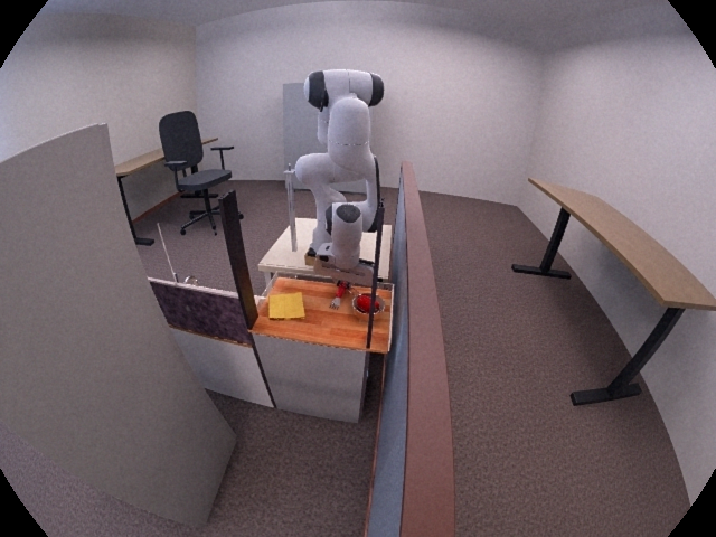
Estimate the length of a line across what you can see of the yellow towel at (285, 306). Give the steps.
Real size ~ 10.9 cm
Edges: (268, 309), (303, 305)
Size in pixels = sqrt((303 - 268)**2 + (309 - 305)**2) = 35 px
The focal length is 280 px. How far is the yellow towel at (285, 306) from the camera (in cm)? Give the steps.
Distance from the camera = focal length * real size / size in pixels = 280 * 10.9 / 35 = 87.2 cm
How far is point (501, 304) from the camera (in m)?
1.660
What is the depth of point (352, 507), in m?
0.720
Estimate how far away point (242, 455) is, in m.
0.842
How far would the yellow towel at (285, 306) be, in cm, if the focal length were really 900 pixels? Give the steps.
Distance from the camera = focal length * real size / size in pixels = 900 * 10.9 / 35 = 280.3 cm
